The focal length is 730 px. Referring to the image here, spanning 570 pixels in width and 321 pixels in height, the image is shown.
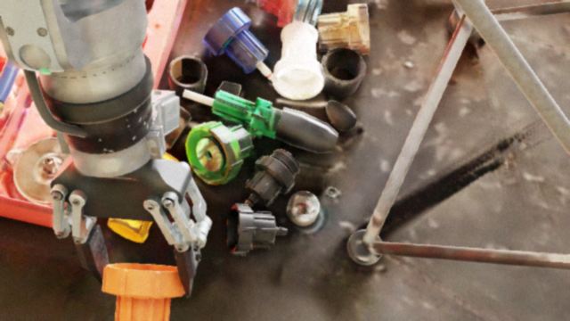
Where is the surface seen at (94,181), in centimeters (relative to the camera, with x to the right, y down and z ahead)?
(-12.6, 1.4, 48.1)

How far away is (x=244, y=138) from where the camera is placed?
0.715m

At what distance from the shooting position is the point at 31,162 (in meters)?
0.672

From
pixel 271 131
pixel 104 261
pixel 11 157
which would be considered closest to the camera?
pixel 104 261

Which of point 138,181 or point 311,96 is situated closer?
point 138,181

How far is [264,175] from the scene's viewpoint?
0.699 metres

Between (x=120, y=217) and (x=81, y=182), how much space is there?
3.6 cm

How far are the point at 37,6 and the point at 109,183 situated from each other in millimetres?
159

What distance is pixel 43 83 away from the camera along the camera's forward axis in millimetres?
423

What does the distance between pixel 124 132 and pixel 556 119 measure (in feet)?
0.874

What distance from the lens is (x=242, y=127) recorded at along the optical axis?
725 millimetres

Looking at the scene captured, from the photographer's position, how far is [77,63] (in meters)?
0.379

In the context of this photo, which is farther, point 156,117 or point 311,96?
point 311,96

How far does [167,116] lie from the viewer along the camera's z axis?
0.514 m

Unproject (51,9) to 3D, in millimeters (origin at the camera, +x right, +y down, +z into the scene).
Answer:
(-112, -72, 350)

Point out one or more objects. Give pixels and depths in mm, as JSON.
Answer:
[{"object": "grey stand", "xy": [464, 25], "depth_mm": 614}, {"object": "white tube adapter", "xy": [301, 60], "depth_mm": 741}, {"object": "blue adapter cap", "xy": [220, 39], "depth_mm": 757}, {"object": "green round adapter cap", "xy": [223, 146], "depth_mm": 681}, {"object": "dark ring", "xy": [191, 68], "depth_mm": 770}, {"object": "long green adapter", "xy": [229, 107], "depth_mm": 729}]

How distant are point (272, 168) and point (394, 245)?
13.6cm

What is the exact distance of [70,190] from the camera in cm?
49.1
